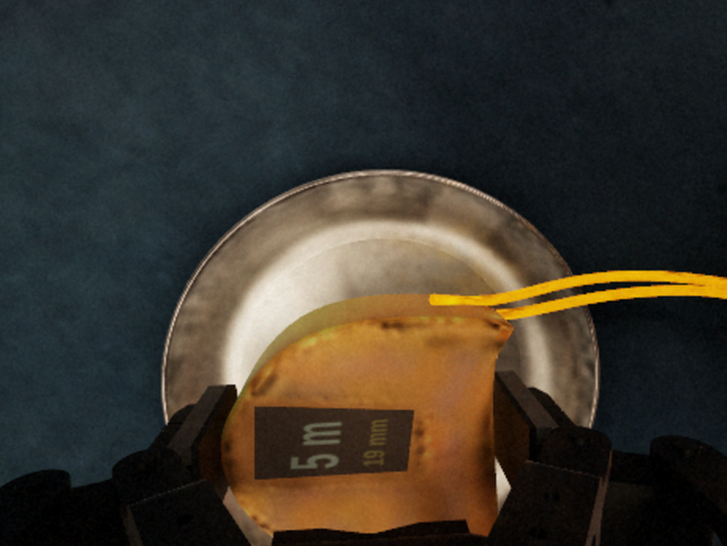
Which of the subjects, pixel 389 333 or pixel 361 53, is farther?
pixel 361 53

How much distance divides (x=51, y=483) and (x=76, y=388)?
8.9 centimetres

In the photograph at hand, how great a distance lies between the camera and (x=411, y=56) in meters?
0.16

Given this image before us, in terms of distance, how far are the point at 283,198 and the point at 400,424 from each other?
0.235 ft

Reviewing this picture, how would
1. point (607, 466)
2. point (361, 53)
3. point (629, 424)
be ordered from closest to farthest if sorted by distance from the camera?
point (607, 466), point (361, 53), point (629, 424)

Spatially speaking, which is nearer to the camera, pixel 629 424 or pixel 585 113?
pixel 585 113

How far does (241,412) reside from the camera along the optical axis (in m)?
0.13

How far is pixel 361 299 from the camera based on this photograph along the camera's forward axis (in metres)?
0.15

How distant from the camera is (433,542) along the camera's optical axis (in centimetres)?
8.1

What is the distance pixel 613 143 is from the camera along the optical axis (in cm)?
16.9

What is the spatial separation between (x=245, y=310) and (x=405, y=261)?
0.177 feet

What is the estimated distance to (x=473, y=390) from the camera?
0.13 m

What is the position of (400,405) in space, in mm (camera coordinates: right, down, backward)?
(9, 31, -126)

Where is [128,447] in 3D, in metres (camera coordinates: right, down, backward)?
(-0.080, 0.059, -0.184)

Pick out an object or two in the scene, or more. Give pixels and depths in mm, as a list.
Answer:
- yellow tape measure [419,436]: 128 mm

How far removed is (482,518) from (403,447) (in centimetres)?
2.8

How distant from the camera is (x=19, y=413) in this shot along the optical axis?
181mm

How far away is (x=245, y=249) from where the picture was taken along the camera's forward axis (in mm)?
165
